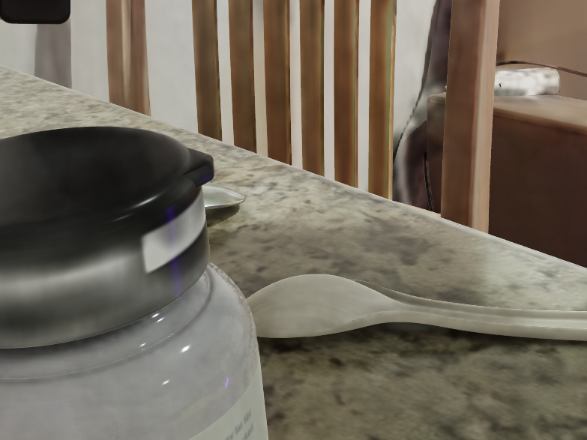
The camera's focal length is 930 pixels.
The offset in depth of the surface at (495, 160) relative to the surface at (305, 110) is 0.391 meters.
The offset in depth of the surface at (151, 121) relative to the spoon at (292, 309) is 0.233 meters.
The offset in depth of the surface at (410, 91) relative to the surface at (15, 137) is 1.440 meters.
The camera depth at the surface at (39, 372) is 0.108 meters.
From the lens, the surface at (243, 310) is about 0.126 meters away.
